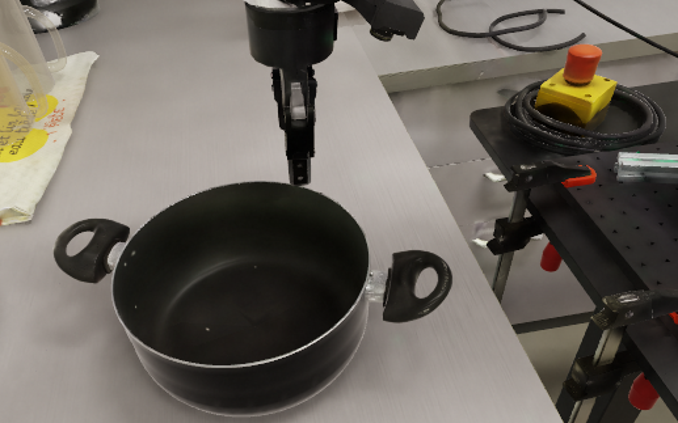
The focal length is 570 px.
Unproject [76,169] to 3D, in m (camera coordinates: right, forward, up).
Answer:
(-0.392, 0.833, 0.062)

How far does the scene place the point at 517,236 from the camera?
708mm

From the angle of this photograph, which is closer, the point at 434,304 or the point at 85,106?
the point at 434,304

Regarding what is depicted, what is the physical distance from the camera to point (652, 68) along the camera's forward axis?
1170 millimetres

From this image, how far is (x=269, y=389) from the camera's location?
46.6 centimetres

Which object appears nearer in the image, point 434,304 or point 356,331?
point 434,304

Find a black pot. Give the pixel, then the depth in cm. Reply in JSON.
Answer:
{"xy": [232, 328], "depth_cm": 59.2}

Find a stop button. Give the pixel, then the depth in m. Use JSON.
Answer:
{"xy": [589, 97], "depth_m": 0.736}

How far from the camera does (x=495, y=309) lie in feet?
1.988

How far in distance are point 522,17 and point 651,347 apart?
2.704 ft

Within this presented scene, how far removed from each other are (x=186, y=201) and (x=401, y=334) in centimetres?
26.6

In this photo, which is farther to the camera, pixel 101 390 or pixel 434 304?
pixel 101 390

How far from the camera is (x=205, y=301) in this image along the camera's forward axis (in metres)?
0.621

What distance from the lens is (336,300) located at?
2.028 feet

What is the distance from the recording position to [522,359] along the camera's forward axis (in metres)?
0.558

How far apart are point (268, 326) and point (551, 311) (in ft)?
4.090

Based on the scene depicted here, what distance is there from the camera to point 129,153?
85.9cm

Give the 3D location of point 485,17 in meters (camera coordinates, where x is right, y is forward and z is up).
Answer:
(0.288, 1.178, 0.382)

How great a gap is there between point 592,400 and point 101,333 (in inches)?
20.26
